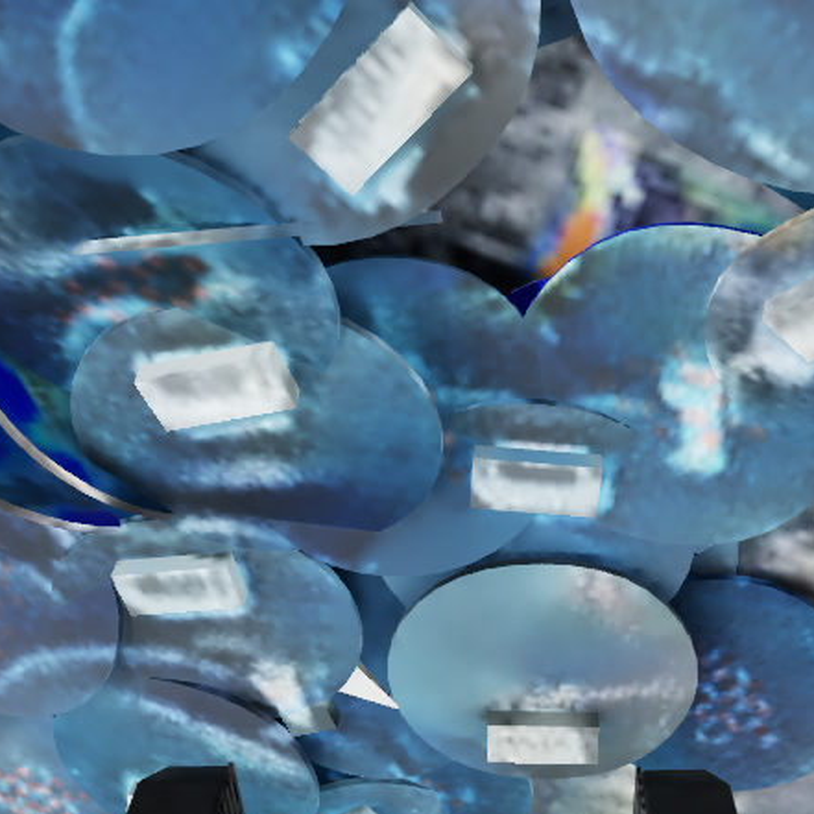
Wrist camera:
the point at (482,290) lateral position vs fingertips: 0.4 cm right
remaining fingertip advance to the point at (482,290): 2.1 cm
